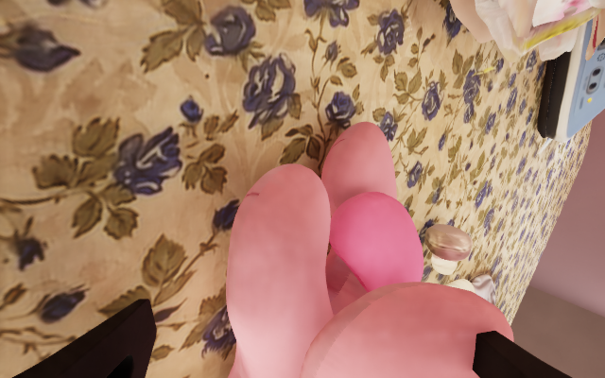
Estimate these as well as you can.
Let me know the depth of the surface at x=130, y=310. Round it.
4 inches

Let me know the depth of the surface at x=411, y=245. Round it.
6 inches

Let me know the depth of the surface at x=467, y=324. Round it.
3 inches

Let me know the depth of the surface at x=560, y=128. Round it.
17 inches

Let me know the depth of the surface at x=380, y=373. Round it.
3 inches

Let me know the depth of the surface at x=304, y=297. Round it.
4 inches

